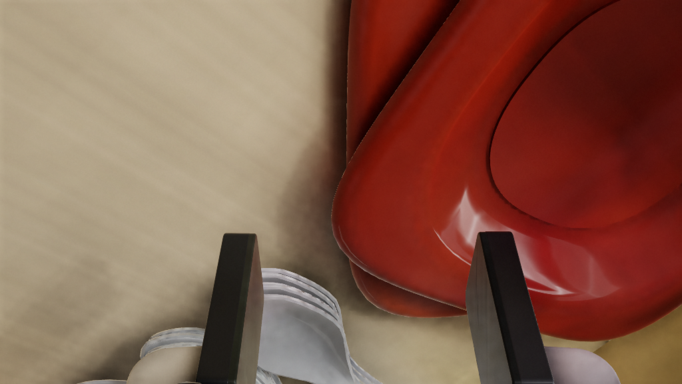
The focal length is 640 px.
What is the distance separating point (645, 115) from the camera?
0.626 feet

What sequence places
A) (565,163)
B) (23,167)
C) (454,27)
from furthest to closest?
(565,163) > (23,167) > (454,27)

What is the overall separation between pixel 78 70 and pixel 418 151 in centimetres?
8.6

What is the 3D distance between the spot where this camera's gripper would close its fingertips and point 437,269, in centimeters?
5.8

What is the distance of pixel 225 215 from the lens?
0.19 metres

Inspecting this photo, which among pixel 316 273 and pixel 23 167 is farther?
pixel 316 273

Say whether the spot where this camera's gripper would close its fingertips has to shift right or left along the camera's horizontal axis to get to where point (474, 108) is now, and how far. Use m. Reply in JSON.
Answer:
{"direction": "right", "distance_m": 0.030}

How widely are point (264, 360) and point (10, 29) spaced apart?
0.400ft

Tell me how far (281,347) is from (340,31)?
0.11 metres

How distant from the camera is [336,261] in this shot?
21.2cm

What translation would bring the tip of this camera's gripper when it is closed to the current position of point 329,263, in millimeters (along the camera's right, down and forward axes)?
(-9, 9, 71)

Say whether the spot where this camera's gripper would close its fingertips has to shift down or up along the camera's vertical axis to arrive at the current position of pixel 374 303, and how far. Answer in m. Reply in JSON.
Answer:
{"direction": "down", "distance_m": 0.023}

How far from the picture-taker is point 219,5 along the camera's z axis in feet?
0.50

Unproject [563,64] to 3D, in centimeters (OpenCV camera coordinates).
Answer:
(6.0, -3.5, 17.4)

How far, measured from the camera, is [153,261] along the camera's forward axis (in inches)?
7.73

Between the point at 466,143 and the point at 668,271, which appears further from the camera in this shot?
the point at 668,271

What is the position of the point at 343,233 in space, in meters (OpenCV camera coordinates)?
(0.001, 0.012, 0.179)

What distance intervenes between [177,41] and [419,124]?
0.06 meters

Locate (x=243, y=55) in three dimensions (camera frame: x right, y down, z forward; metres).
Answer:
(-0.025, -0.034, 0.161)

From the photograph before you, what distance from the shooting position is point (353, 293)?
8.80 inches

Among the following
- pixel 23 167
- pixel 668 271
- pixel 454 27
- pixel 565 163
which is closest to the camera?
pixel 454 27

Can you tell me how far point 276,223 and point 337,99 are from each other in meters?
0.05

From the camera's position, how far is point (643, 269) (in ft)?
0.73

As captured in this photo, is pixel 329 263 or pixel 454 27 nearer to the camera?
pixel 454 27

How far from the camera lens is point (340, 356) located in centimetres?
21.5

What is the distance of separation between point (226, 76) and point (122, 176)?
0.04 metres

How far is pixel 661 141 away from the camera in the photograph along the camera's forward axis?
0.651 feet
